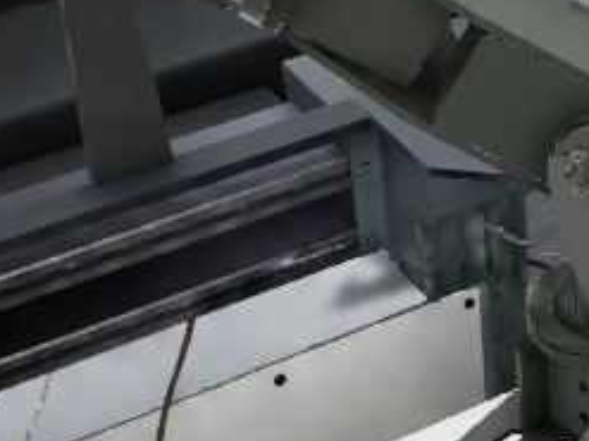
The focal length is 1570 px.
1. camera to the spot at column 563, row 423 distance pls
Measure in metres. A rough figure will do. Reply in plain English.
Roughly 0.50 m from the viewpoint.
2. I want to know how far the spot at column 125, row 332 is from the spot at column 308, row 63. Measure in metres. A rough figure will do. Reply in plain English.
Straight line: 0.20 m.
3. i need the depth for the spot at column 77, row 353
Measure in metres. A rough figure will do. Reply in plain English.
Close to 0.89 m.
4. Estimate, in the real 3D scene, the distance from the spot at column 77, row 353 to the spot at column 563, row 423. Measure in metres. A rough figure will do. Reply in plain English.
Around 0.45 m, point to point.
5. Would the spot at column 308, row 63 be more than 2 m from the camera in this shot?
nope
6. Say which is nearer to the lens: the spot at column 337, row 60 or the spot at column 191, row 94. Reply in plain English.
Closer: the spot at column 337, row 60
